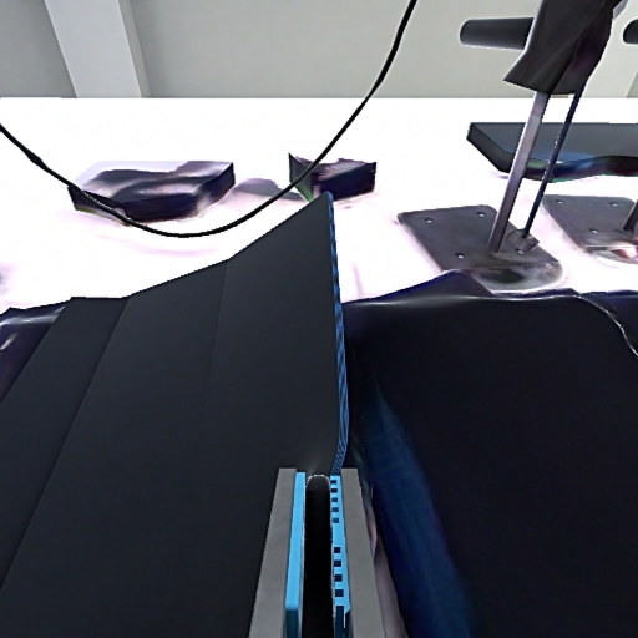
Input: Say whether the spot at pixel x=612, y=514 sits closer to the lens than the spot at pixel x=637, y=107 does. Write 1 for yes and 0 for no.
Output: 1
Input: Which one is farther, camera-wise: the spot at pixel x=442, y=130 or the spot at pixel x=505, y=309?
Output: the spot at pixel x=442, y=130
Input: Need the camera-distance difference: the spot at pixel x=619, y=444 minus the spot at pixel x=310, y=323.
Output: about 2.2 in
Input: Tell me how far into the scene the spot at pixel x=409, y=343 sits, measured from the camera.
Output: about 15.5 in
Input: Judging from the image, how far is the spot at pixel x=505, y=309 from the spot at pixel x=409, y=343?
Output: about 5.0 in
